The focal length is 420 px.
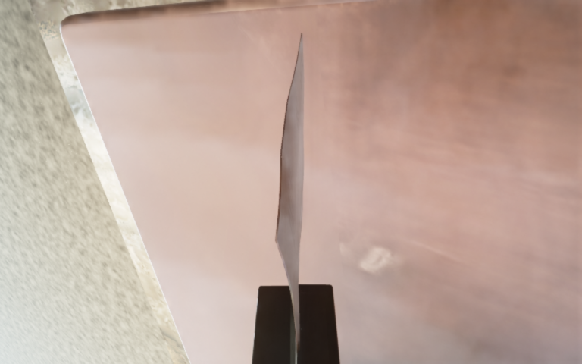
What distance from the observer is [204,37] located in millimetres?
250

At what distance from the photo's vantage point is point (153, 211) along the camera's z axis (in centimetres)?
37.5

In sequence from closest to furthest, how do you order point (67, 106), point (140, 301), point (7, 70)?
point (67, 106)
point (7, 70)
point (140, 301)

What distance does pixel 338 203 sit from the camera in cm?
26.1

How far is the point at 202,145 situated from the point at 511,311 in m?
0.218

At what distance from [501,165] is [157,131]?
0.762ft

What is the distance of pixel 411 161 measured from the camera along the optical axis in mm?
221

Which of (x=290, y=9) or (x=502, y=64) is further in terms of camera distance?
(x=290, y=9)

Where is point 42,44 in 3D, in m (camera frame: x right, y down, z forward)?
(-0.716, -0.395, 1.218)

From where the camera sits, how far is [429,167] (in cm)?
21.8

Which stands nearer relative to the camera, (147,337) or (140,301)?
(140,301)

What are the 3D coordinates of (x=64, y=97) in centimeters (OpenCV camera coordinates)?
(-68.9, -25.6, 128.6)

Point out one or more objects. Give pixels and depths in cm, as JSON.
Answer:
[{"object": "thin rectangular sheet", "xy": [295, 158], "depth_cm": 11.5}]

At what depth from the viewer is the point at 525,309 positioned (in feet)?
0.754

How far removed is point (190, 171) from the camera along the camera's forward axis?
320 millimetres

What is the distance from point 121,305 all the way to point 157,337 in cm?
21.0

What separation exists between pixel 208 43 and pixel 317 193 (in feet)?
0.365

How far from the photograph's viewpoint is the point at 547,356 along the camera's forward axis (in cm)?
23.7
